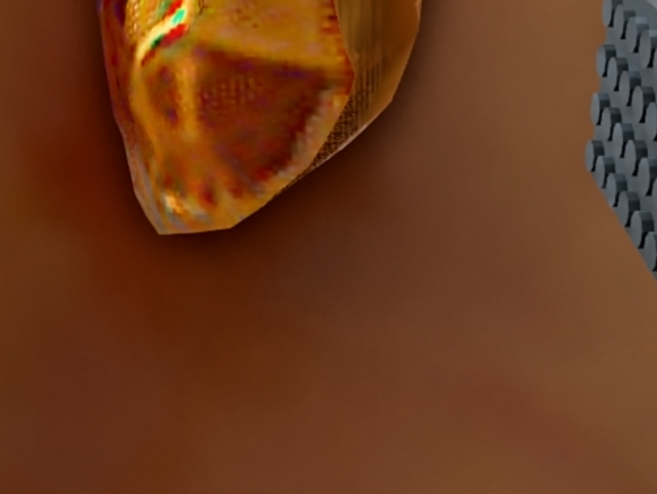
Operator: Estimate how far point 292,70 lies from point 491,305 in the physical scene. (in inches)
Robot: 3 inches
Operator: Compute the depth of point 618,418 in camera coordinates. (in inches)
Robot: 9 inches
Operator: What's the z-distance of point 491,305 from the camera in inches?
Robot: 9 inches
Operator: Farther one, point 429,452 or point 292,70?
Robot: point 429,452
Operator: Which of these is closer to the viewer: point 136,245 or point 210,8?
Robot: point 210,8
Operator: camera to point 346,261 distance pls
(in inches)
Robot: 9 inches
Operator: Calculate the distance from point 429,452 to point 136,245. (in inches)
Robot: 3 inches
